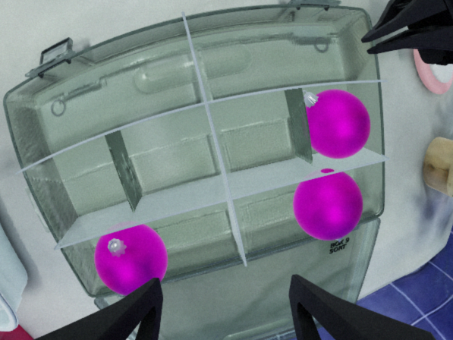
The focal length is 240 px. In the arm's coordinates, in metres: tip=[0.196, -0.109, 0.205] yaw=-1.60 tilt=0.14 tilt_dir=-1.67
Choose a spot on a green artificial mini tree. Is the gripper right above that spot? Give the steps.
Green artificial mini tree: at (437, 168)
Spot straight below the gripper: (205, 204)
Gap right in the picture ≈ 0.292 m
Gap up in the picture ≈ 0.040 m
Picture right, in the arm's axes = (cos(yaw), sin(yaw)) = (cos(-1.60), sin(-1.60)) = (-0.029, -1.000)
Picture up, in the arm's axes = (-sin(yaw), cos(yaw)) = (1.000, -0.029)
Move = gap right × picture right + gap up × picture up = 0.292 × (-0.029, -1.000) + 0.040 × (1.000, -0.029) = (0.032, -0.293) m
Target = tip + move = (0.196, -0.109) + (0.032, -0.293) = (0.228, -0.402) m
Distance to move = √(0.032² + (-0.293)²) = 0.295 m
Lined up (within 0.02 m)? 0.295 ≥ 0.02, so no
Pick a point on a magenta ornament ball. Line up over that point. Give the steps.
Magenta ornament ball: at (326, 199)
Spot straight below the gripper: (205, 204)
Gap right in the picture ≈ 0.078 m
Gap up in the picture ≈ 0.025 m
Picture right, in the arm's axes = (cos(yaw), sin(yaw)) = (cos(-1.60), sin(-1.60)) = (-0.029, -1.000)
Picture up, in the arm's axes = (-sin(yaw), cos(yaw)) = (1.000, -0.029)
Move = gap right × picture right + gap up × picture up = 0.078 × (-0.029, -1.000) + 0.025 × (1.000, -0.029) = (0.023, -0.079) m
Target = tip + move = (0.196, -0.109) + (0.023, -0.079) = (0.219, -0.188) m
Distance to move = √(0.023² + (-0.079)²) = 0.082 m
Lined up before moving (within 0.02 m)? 0.082 ≥ 0.02, so no
